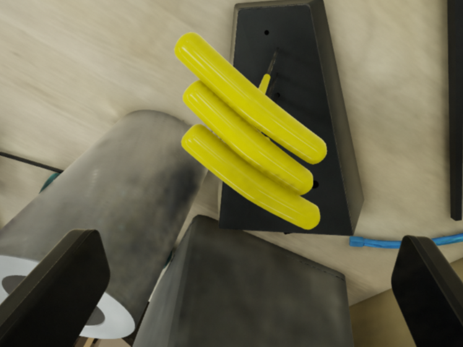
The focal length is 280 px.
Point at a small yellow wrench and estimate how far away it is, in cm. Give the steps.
Location: (275, 201)
Opposite edges: (185, 133), (315, 226)
Size in the image = sqrt((315 - 185)^2 + (226 - 133)^2) = 160 px
Physical size: about 7.7 cm
Depth = focal length * physical size / size in the image = 280 * 7.7 / 160 = 13.5 cm
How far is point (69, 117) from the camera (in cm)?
27.9
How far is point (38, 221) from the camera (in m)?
0.156
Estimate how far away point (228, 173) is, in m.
0.122
